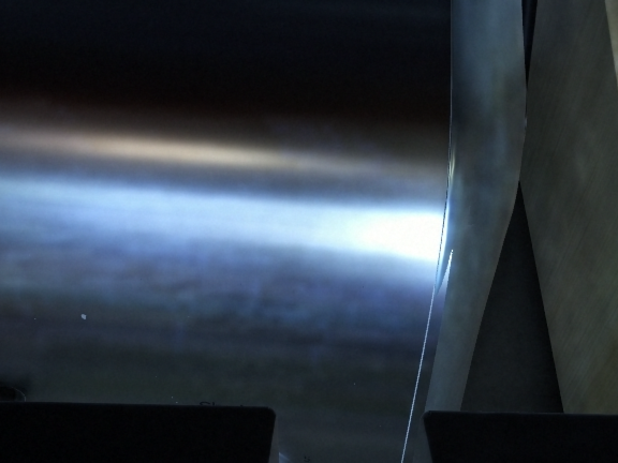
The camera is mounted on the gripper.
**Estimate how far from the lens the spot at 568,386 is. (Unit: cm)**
Approximately 36.0cm.

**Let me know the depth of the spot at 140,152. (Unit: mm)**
Approximately 191mm.

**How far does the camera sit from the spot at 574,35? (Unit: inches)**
Approximately 14.1in.

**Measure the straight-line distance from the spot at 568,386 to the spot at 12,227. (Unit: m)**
Approximately 0.246m.

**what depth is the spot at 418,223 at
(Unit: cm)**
Approximately 19.1cm.

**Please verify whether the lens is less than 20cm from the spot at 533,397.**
No.

